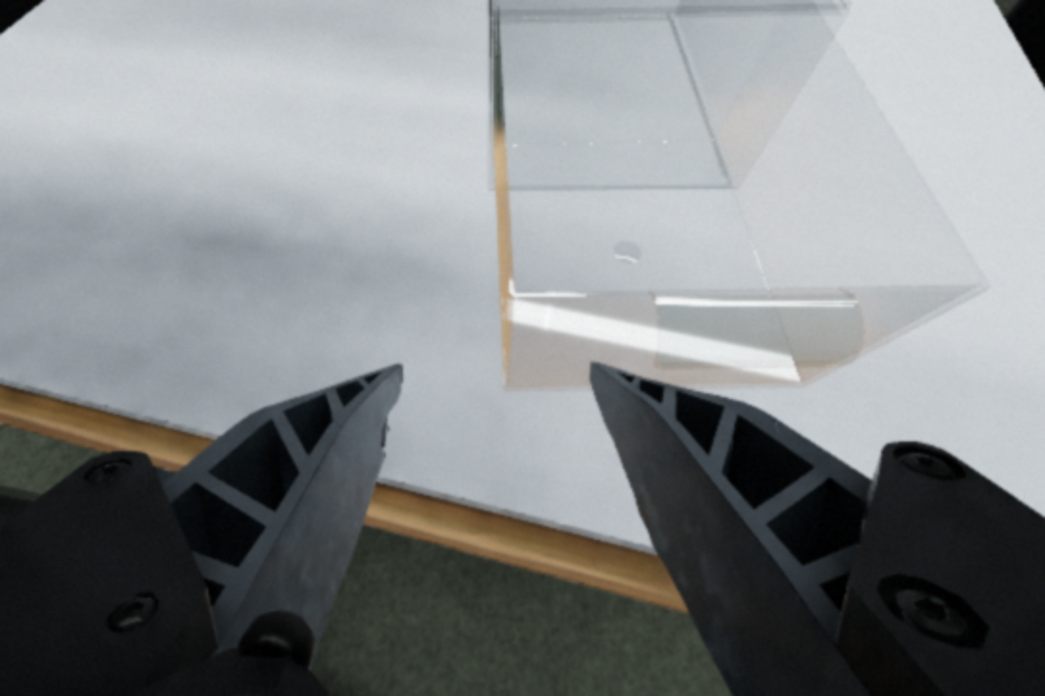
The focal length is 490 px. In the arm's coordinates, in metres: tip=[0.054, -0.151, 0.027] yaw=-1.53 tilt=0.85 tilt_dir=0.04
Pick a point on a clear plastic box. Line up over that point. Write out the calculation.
Clear plastic box: pixel (683, 205)
Where the gripper would land: (492, 472)
Gap right in the image ≈ 0.113 m
Gap up in the image ≈ 0.146 m
Image right, in the arm's axes = (cos(yaw), sin(yaw)) = (cos(-1.53), sin(-1.53)) = (0.041, -0.999)
Image up, in the arm's axes = (-sin(yaw), cos(yaw)) = (0.999, 0.041)
Move = gap right × image right + gap up × image up = 0.113 × (0.041, -0.999) + 0.146 × (0.999, 0.041) = (0.150, -0.107) m
New position = tip + move = (0.054, -0.151) + (0.150, -0.107) = (0.204, -0.258) m
Length of the move = √(0.150² + (-0.107)²) = 0.184 m
Lined up before the move (within 0.02 m)? 0.184 ≥ 0.02, so no
